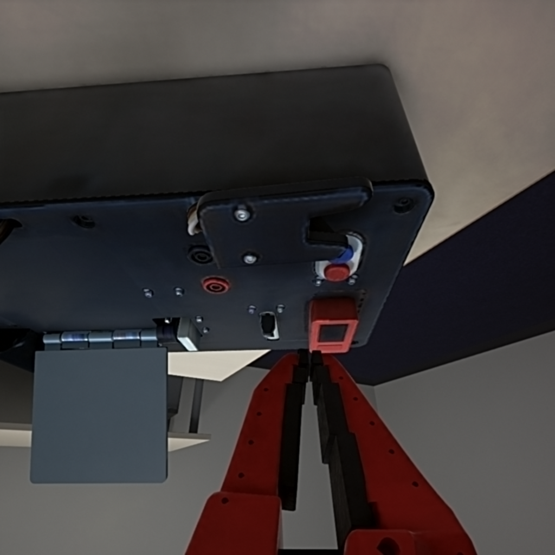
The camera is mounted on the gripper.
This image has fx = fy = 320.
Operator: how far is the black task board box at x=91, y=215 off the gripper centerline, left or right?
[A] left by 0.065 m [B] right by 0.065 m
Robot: [A] left by 0.065 m
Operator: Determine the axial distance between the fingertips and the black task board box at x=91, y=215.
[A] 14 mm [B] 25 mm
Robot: [A] 14 mm
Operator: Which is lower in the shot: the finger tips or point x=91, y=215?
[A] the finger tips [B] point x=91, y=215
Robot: [A] the finger tips
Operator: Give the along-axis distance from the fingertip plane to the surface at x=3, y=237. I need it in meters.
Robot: 0.009 m
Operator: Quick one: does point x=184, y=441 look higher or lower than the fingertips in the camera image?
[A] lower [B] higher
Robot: [A] lower
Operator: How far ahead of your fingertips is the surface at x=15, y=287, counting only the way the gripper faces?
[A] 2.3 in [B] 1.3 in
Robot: [B] 1.3 in
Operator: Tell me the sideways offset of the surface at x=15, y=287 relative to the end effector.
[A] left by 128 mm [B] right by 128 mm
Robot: [A] left by 128 mm
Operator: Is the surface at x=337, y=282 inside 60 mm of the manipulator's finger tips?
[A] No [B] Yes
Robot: [B] Yes
